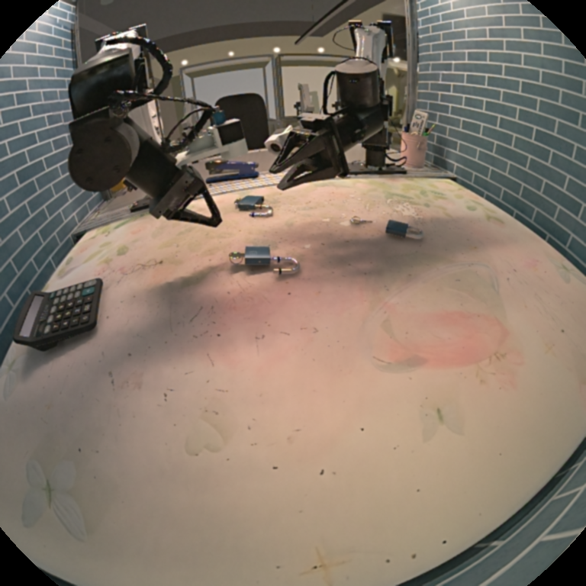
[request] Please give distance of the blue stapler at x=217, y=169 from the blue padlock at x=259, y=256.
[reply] 466 mm
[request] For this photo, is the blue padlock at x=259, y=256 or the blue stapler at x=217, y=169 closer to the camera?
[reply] the blue padlock
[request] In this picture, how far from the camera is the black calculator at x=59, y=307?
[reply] 269 mm
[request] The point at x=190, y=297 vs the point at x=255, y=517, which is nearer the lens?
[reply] the point at x=255, y=517
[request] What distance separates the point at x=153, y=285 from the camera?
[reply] 331 mm
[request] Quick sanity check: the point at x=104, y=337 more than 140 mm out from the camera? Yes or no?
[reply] yes
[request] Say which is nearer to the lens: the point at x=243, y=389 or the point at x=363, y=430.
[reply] the point at x=363, y=430
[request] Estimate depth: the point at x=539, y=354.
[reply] 197 mm
